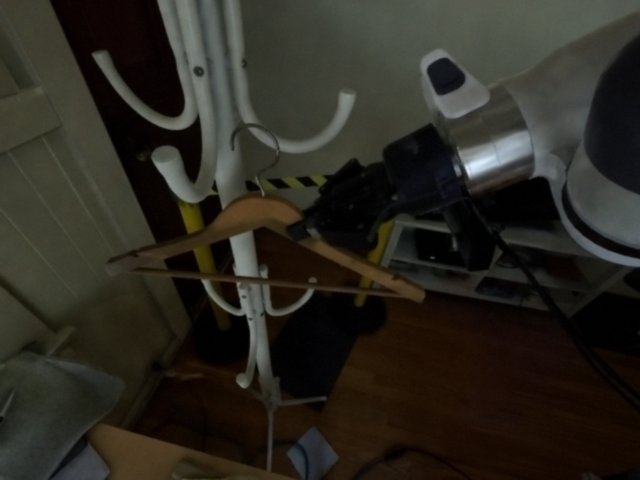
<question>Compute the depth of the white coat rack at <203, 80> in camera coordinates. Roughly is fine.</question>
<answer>The camera is 11in from the white coat rack at <203, 80>.</answer>
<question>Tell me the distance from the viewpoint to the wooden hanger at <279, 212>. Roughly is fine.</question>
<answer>Close to 12in.</answer>
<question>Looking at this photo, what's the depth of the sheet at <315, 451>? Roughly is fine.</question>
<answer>Around 49in.</answer>
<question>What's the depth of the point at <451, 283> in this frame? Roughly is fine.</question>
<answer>It's about 70in away.</answer>
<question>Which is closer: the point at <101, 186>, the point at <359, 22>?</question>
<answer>The point at <101, 186> is nearer.</answer>
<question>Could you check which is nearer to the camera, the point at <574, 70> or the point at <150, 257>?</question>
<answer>Going with the point at <574, 70>.</answer>
